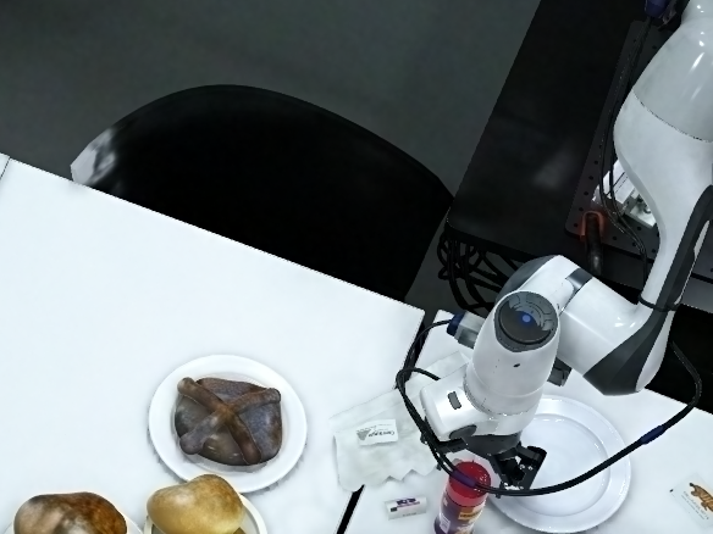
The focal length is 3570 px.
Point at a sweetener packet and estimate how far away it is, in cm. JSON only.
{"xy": [370, 432], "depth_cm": 425.8}
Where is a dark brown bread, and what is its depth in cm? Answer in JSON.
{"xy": [202, 411], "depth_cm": 421.9}
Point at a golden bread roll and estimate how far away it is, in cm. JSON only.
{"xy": [170, 505], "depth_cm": 409.6}
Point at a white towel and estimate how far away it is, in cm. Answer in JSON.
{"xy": [394, 463], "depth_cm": 423.9}
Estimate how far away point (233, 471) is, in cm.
421.1
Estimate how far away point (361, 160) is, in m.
4.49
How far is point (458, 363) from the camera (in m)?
4.32
